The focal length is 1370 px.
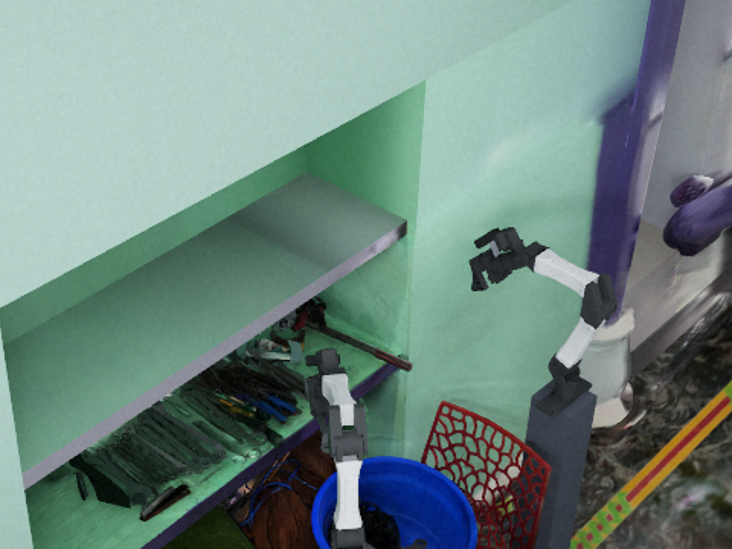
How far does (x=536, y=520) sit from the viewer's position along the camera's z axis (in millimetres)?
4089

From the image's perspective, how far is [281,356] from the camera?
13.591 feet

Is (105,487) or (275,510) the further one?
(275,510)

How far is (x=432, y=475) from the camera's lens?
13.715 feet

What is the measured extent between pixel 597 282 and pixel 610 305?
7.4 centimetres

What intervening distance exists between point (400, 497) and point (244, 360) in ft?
2.148

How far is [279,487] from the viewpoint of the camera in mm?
4177

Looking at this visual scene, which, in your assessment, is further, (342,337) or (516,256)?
(342,337)

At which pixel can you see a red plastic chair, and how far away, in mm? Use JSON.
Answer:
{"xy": [490, 423], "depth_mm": 4178}

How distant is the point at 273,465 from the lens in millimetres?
4208

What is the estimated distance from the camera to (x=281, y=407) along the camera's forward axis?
394.6 cm

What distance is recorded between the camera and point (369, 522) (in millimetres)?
4177

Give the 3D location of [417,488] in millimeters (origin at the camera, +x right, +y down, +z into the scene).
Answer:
(157, 659, 4222)

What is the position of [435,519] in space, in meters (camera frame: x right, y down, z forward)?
(0.213, 0.753, 4.225)

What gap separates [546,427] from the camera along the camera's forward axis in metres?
4.094

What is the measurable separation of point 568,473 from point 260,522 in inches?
37.19

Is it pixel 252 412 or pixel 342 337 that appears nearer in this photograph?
pixel 252 412

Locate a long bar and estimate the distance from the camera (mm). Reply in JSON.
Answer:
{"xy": [377, 353], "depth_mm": 4166}

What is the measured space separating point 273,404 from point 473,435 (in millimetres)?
662
